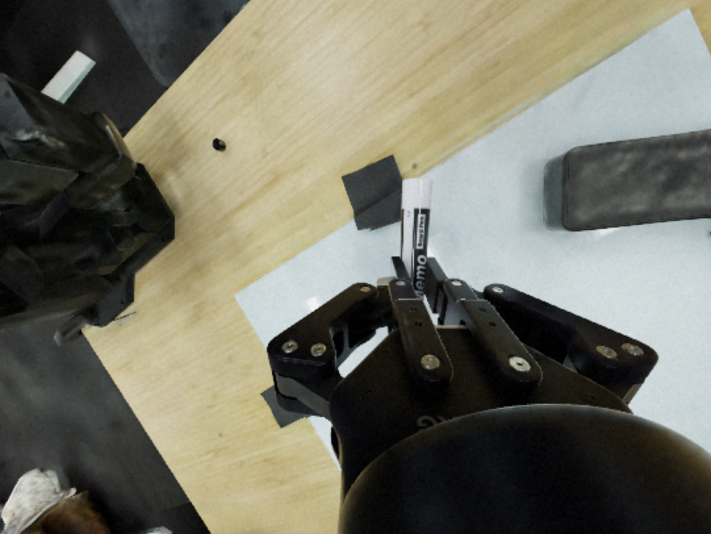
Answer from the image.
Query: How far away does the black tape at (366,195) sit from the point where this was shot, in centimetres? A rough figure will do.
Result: 22
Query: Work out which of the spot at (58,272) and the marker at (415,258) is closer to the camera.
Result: marker at (415,258)
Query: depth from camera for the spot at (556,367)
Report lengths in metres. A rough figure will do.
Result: 0.08
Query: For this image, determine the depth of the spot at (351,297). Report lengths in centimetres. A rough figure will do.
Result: 11
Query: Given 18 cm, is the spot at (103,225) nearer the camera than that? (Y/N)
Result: N
